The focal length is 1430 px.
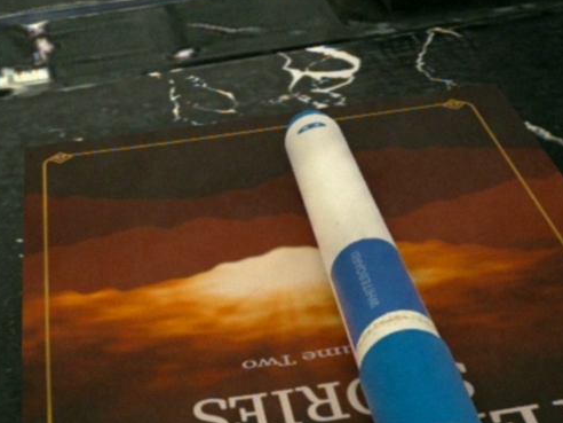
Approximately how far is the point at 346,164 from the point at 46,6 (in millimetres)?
259

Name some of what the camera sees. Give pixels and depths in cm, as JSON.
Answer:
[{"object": "large blue cap", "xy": [441, 420], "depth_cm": 24.9}, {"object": "large white marker", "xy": [355, 258], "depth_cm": 30.3}]

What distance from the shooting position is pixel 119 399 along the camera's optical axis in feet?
0.962

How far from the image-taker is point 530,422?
0.279m

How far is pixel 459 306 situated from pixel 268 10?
0.259 meters

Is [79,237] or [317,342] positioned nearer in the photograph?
[317,342]

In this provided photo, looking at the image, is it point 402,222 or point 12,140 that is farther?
point 12,140

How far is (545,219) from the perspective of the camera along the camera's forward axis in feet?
1.138

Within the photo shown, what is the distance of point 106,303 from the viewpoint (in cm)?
32.6

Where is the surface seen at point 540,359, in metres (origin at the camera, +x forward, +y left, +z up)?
(0.297, -0.054, -0.031)

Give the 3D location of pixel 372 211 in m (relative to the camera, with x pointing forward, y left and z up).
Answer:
(0.323, -0.021, 0.000)

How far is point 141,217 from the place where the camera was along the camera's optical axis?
14.28 inches

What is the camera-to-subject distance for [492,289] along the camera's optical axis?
12.66 inches

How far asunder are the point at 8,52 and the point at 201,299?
24.0 cm

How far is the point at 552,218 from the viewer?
0.347 meters

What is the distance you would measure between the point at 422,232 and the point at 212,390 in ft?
0.252

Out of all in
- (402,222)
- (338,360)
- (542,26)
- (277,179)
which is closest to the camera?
(338,360)

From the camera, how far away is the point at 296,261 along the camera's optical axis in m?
0.339
